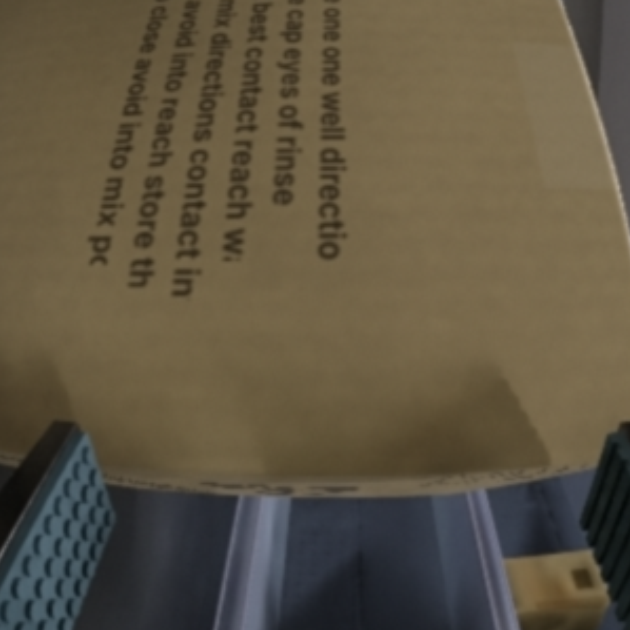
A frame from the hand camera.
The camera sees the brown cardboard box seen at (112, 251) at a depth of thirteen centimetres.
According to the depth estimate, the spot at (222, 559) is one hundred three centimetres from the camera.
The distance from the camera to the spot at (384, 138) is fourteen centimetres.
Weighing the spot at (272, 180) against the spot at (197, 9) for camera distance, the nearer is the spot at (272, 180).
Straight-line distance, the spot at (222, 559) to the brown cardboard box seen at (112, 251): one hundred two centimetres.
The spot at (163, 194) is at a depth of thirteen centimetres.
